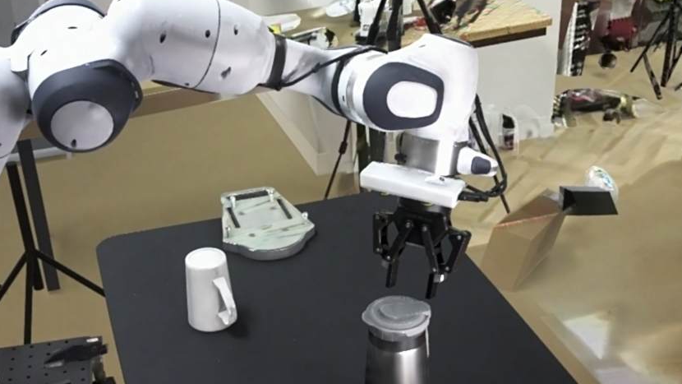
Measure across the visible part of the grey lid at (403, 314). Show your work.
Real size ≈ 8.8 cm
Edge pixels: (367, 307), (428, 320)
Apparent size = √((428 − 367)² + (320 − 307)²) = 62 px
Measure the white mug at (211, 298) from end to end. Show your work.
Real size ≈ 14.5 cm
Edge pixels: (208, 248), (213, 331)
Apparent size = √((213 − 208)² + (331 − 248)²) = 83 px
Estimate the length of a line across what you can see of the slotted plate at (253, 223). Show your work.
Real size ≈ 17.7 cm
Edge pixels: (222, 225), (309, 221)
Apparent size = √((309 − 222)² + (225 − 221)²) = 87 px
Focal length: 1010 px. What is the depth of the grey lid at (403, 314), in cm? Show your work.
Depth = focal length × real size ÷ apparent size = 1010 × 8.8 ÷ 62 = 143.4 cm
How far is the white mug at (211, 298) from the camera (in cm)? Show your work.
Depth = focal length × real size ÷ apparent size = 1010 × 14.5 ÷ 83 = 176.4 cm
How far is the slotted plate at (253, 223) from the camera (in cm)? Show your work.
Depth = focal length × real size ÷ apparent size = 1010 × 17.7 ÷ 87 = 205.5 cm
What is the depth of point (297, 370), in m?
1.667
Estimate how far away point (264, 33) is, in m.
1.193
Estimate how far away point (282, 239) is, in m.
2.005
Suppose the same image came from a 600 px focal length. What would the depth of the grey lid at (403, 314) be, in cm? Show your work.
Depth = focal length × real size ÷ apparent size = 600 × 8.8 ÷ 62 = 85.2 cm
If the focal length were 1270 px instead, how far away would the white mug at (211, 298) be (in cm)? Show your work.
Depth = focal length × real size ÷ apparent size = 1270 × 14.5 ÷ 83 = 221.9 cm
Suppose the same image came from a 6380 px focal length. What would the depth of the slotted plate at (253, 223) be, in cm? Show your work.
Depth = focal length × real size ÷ apparent size = 6380 × 17.7 ÷ 87 = 1298.0 cm
